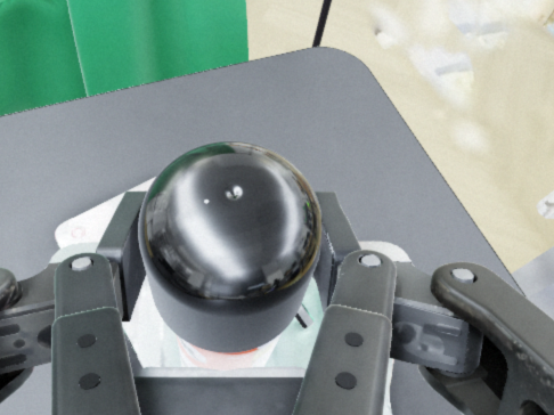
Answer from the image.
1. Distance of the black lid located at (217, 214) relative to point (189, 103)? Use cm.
35.2cm
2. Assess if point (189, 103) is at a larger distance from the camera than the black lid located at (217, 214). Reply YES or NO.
YES
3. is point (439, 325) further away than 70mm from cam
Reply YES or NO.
YES
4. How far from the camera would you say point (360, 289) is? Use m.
0.101m
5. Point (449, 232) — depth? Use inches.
16.4in
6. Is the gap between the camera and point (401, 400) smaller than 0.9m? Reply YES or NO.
YES
